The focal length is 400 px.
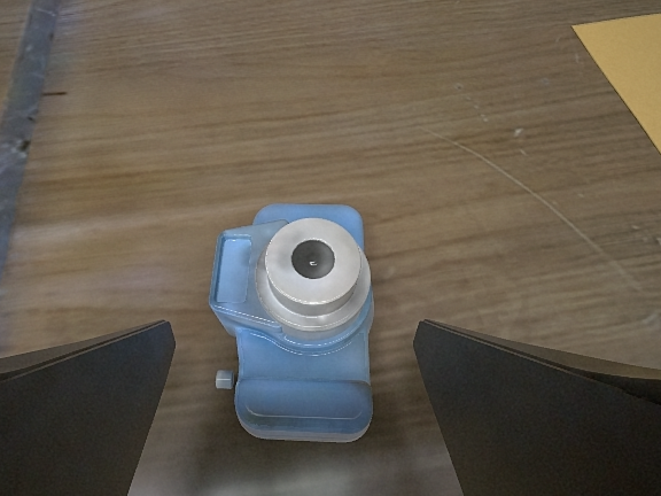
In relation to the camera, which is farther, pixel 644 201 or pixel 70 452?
pixel 644 201

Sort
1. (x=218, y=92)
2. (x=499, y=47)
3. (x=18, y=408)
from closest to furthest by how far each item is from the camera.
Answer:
(x=18, y=408), (x=218, y=92), (x=499, y=47)

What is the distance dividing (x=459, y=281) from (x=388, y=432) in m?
0.065

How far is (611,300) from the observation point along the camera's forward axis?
16.8 centimetres

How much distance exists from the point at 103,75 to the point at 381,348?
20.4 centimetres

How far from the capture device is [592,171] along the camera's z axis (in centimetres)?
19.7

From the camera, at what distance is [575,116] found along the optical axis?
0.212m

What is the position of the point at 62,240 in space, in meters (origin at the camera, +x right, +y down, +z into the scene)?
(-0.117, -0.003, 0.164)

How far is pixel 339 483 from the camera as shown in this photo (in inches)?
5.21

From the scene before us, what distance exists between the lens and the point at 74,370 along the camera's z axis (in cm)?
6.5

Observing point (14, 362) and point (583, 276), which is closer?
point (14, 362)

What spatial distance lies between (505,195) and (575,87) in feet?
0.273

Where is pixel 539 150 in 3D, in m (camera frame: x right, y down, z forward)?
(0.098, -0.046, 0.201)

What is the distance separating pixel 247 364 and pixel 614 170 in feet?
0.611

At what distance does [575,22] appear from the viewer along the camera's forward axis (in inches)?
9.64

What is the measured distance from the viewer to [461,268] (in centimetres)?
17.0

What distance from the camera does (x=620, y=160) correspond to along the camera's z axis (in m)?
0.200
